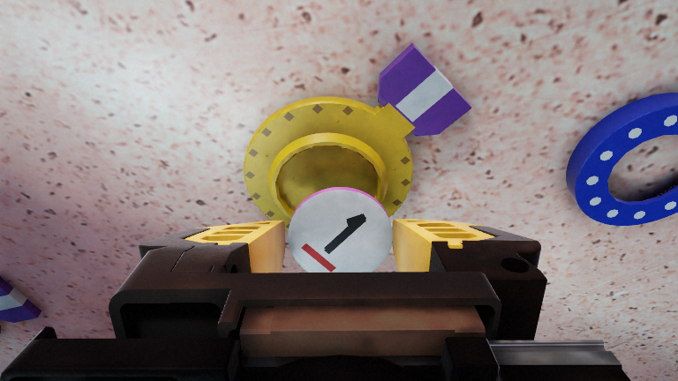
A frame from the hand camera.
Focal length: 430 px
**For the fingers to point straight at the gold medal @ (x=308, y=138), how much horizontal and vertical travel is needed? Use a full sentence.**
Aiming the tool tip at the gold medal @ (x=308, y=138) without moving forward requires 1.2cm to the left and 3.5cm up.

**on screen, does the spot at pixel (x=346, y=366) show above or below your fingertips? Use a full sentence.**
The spot at pixel (x=346, y=366) appears below the fingertips in the frame.

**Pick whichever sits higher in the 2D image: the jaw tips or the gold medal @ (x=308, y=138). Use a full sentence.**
In the 2D image, the gold medal @ (x=308, y=138) appears higher than the jaw tips.

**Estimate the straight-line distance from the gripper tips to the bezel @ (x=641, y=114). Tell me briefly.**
Distance from the fingertips to the bezel @ (x=641, y=114): 12.1cm.

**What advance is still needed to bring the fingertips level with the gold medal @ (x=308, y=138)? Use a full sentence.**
Looking down the gripper's axis, the fingertips are behind the gold medal @ (x=308, y=138) by 1.2cm.

